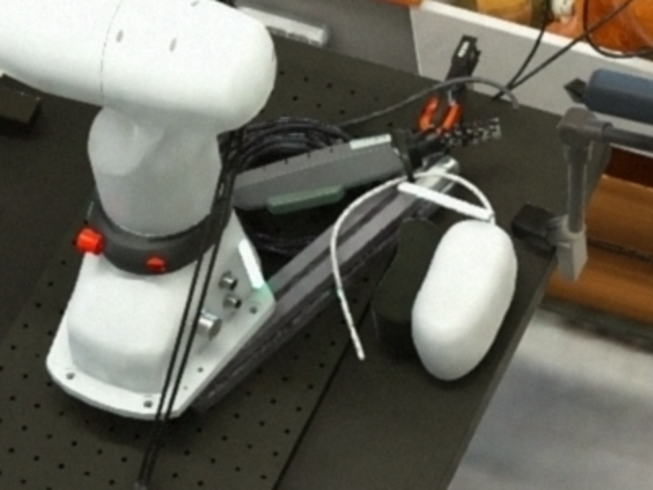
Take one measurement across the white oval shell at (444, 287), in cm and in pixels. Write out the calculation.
True size ≈ 15.8 cm
Edge pixels: (426, 367), (464, 201)
Size in the image = √((464 − 426)² + (367 − 201)²) = 170 px
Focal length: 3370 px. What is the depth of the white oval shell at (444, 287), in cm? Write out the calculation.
Depth = focal length × true size ÷ size in the image = 3370 × 15.8 ÷ 170 = 313.2 cm
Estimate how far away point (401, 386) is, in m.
3.080
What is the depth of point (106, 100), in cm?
282.1
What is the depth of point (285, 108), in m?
3.289
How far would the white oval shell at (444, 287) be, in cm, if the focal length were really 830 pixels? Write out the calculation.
Depth = focal length × true size ÷ size in the image = 830 × 15.8 ÷ 170 = 77.1 cm
